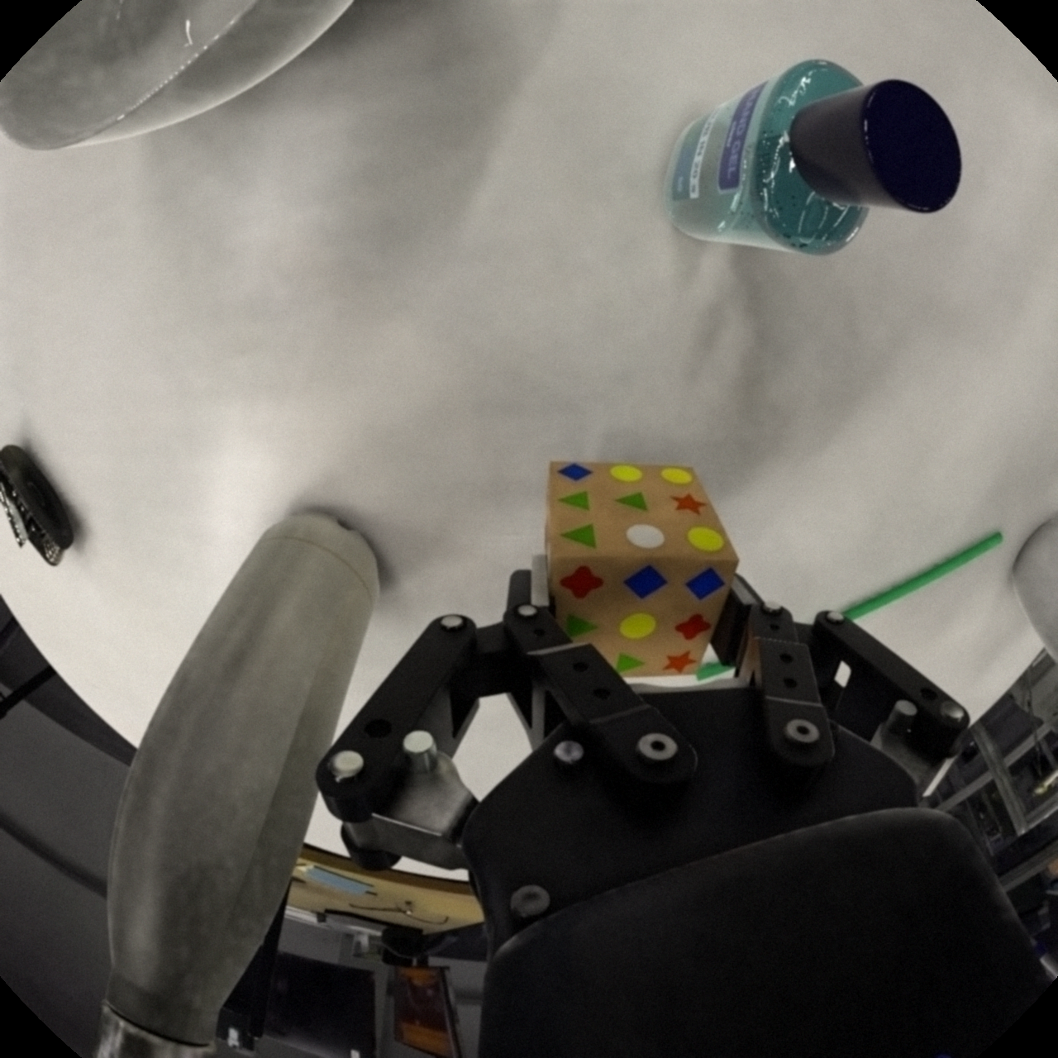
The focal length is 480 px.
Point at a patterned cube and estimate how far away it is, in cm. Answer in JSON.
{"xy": [616, 575], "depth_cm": 12.8}
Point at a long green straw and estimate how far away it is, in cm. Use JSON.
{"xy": [861, 610], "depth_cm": 25.1}
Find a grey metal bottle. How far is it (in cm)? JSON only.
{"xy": [262, 672], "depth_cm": 14.1}
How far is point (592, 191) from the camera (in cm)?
14.0
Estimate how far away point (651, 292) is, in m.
0.16
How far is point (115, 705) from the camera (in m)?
0.38
